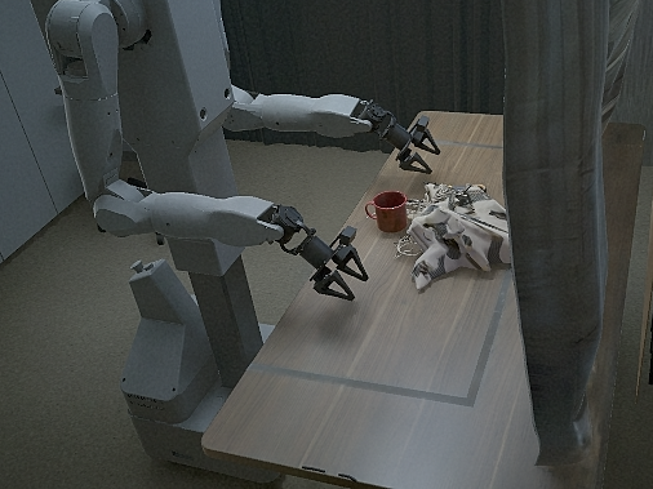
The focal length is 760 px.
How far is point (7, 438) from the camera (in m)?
2.695
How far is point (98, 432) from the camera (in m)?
2.676
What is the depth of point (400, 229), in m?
1.990
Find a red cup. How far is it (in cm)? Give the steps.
Pixel: (387, 222)
Opposite edges: (386, 191), (386, 232)
Span in the image = 232 - 191 = 41 px
Physical span ≈ 11.2 cm
Distance = focal length × physical span / span in the image = 760 × 11.2 / 41 = 207.6 cm
